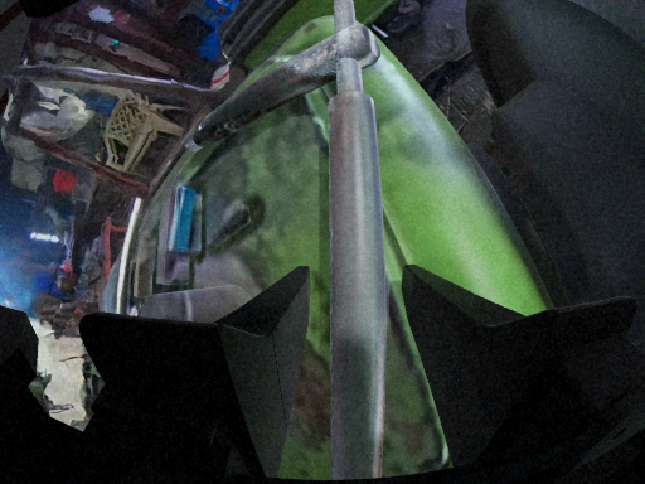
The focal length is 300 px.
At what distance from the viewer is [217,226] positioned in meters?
0.18

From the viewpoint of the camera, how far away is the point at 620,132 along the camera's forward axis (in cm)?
9.2

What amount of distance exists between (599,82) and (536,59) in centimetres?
6.7

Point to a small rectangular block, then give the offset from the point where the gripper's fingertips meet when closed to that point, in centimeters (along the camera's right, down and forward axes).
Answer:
(188, 212), offset (-10.9, -3.5, 9.0)

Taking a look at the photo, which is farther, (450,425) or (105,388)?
(450,425)

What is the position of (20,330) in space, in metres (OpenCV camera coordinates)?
(-0.047, 0.014, 0.029)

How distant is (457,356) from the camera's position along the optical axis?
6.6cm

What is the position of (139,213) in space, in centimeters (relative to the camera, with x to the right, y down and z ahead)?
(-21.1, -3.3, 30.3)

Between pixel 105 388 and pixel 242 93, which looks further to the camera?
pixel 242 93

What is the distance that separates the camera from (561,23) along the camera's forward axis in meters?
0.09

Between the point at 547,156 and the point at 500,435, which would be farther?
the point at 547,156

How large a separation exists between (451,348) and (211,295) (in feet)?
0.40

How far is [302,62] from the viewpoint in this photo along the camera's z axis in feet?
0.44

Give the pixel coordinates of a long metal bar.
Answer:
[367, 300]

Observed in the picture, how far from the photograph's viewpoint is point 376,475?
88 millimetres

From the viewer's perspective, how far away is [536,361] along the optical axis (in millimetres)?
39

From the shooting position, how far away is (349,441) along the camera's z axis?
0.09m

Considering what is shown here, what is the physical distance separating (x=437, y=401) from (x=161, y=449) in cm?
7.3

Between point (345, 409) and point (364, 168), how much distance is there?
0.09m
